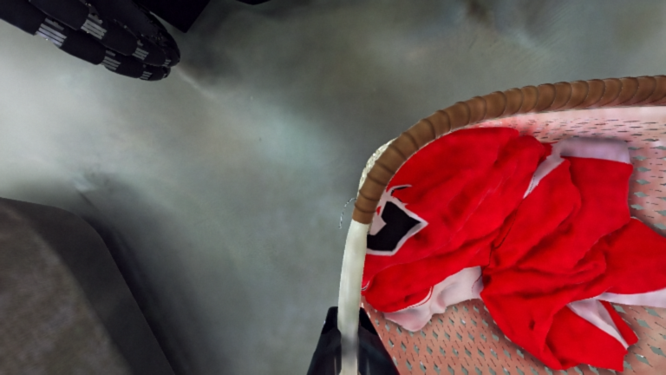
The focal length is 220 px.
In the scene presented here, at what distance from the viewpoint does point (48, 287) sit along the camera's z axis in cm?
23.2

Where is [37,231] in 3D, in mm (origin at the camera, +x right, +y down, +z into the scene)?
(-327, 48, 238)

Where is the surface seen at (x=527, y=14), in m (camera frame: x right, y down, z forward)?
(0.255, -0.226, 0.282)

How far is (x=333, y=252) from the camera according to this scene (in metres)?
0.369

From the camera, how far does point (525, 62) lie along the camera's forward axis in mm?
295

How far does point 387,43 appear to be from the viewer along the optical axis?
292mm

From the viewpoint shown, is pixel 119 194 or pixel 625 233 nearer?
pixel 625 233

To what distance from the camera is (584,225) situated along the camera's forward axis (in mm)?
180

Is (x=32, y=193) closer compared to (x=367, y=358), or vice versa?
(x=367, y=358)

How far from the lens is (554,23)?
0.284 m

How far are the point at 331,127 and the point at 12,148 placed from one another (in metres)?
0.494

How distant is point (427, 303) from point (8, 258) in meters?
0.426

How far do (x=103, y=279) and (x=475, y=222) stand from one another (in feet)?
1.541

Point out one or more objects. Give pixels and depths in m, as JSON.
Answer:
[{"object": "laundry basket", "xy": [587, 101], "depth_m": 0.088}]

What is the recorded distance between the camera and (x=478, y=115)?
0.291 feet

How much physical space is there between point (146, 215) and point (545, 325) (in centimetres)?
52.4

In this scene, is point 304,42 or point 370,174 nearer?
point 370,174

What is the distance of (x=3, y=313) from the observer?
0.658ft
